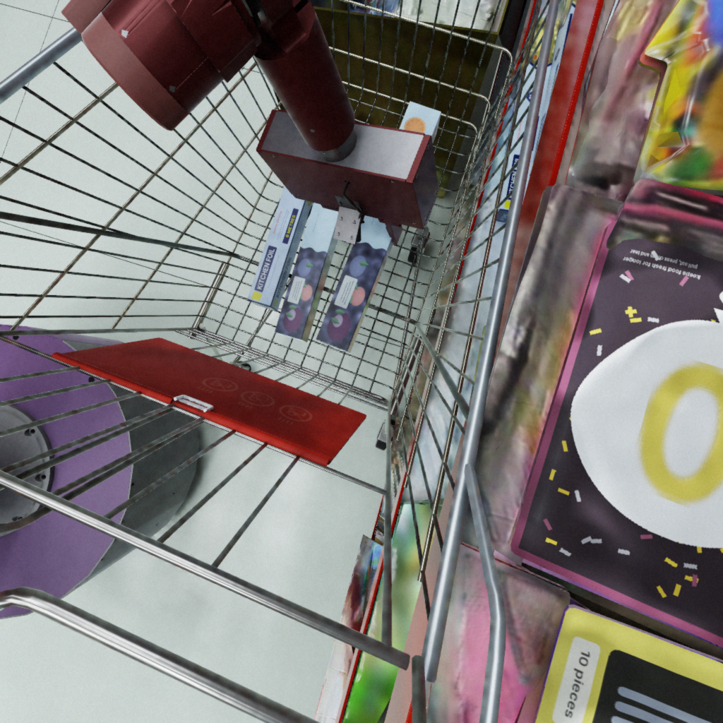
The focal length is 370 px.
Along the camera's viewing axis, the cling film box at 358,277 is 46.6 cm out.
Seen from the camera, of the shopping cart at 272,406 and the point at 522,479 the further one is the shopping cart at 272,406.
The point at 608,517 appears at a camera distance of 18.6 cm.
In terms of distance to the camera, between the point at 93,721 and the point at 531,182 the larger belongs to the point at 93,721.
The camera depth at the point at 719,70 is 19.4 cm.
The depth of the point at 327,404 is 44.8 cm.
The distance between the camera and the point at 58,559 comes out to 69.0 cm.
